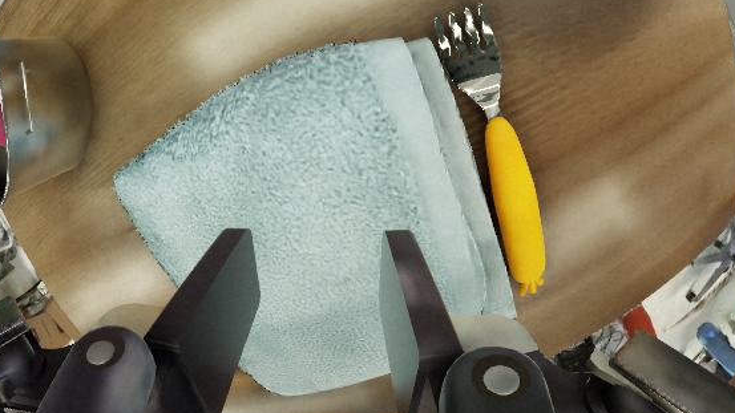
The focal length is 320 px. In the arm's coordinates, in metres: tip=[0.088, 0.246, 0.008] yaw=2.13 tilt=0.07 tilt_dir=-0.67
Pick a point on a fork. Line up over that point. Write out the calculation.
Fork: at (521, 241)
Where the gripper would land: (338, 187)
Offset right in the image ≈ 0.087 m
Offset up in the image ≈ -0.029 m
Image right, in the arm's axes = (cos(yaw), sin(yaw)) = (cos(2.13), sin(2.13)) = (-0.531, 0.848)
Image up, in the arm's axes = (-sin(yaw), cos(yaw)) = (-0.848, -0.531)
Move = offset right * image right + offset up * image up = 0.087 * (-0.531, 0.848) + (-0.029) * (-0.848, -0.531) = (-0.022, 0.089) m
Target = tip + move = (0.088, 0.246) + (-0.022, 0.089) = (0.066, 0.335) m
Length of the move = sqrt((-0.022)^2 + 0.089^2) = 0.092 m
Lined up before the move (within 0.02 m)? 0.092 >= 0.02, so no
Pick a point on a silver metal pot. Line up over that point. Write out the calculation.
Silver metal pot: at (29, 112)
Where the gripper would land: (338, 187)
Offset right in the image ≈ -0.127 m
Offset up in the image ≈ 0.040 m
Image right, in the arm's axes = (cos(yaw), sin(yaw)) = (cos(2.13), sin(2.13)) = (-0.531, 0.848)
Image up, in the arm's axes = (-sin(yaw), cos(yaw)) = (-0.848, -0.531)
Move = offset right * image right + offset up * image up = -0.127 * (-0.531, 0.848) + 0.040 * (-0.848, -0.531) = (0.034, -0.129) m
Target = tip + move = (0.088, 0.246) + (0.034, -0.129) = (0.122, 0.117) m
Length of the move = sqrt(0.034^2 + (-0.129)^2) = 0.133 m
Lined up before the move (within 0.02 m)? 0.133 >= 0.02, so no
